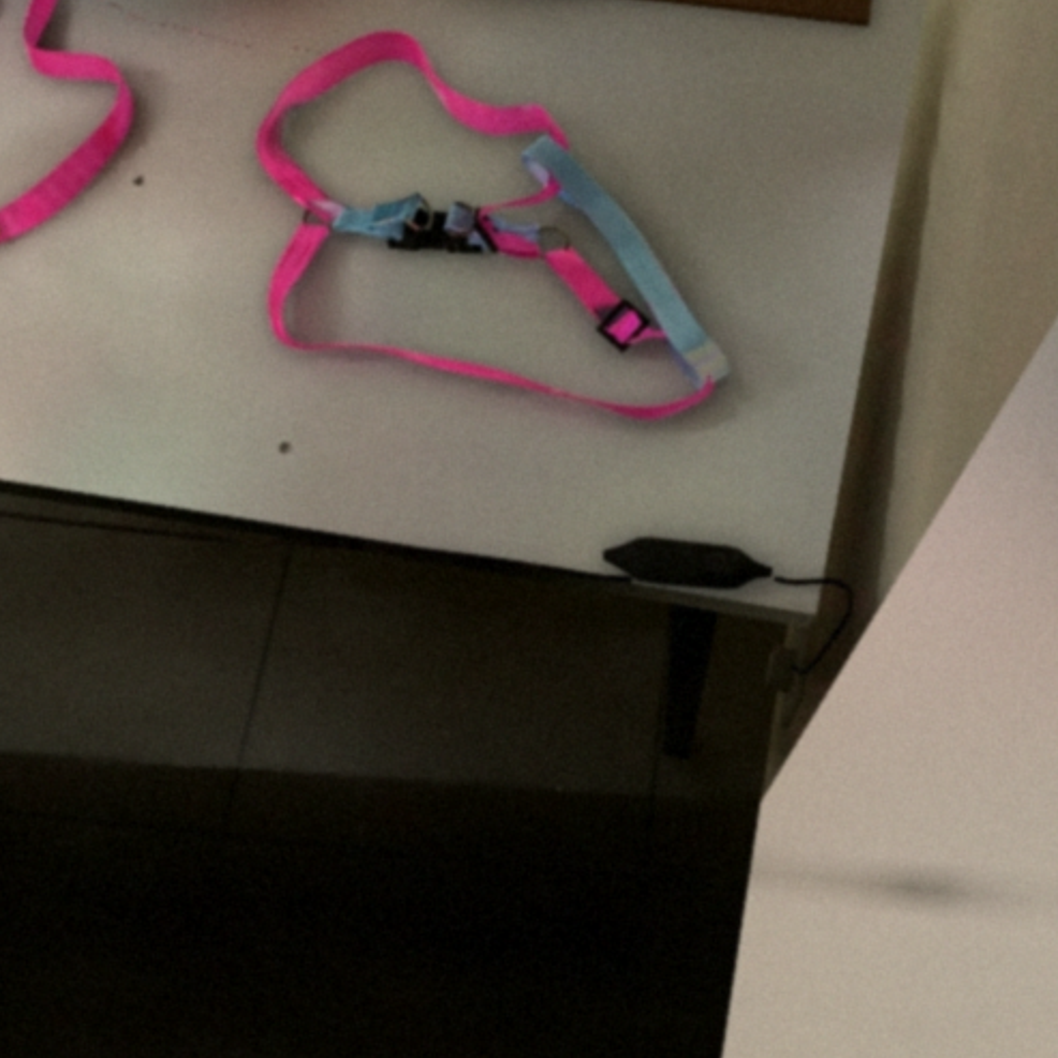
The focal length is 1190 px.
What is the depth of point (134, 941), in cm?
125.2
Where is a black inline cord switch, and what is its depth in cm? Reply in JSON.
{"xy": [666, 556], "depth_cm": 63.4}
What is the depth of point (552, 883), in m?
1.281
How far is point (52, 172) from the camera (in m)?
0.731
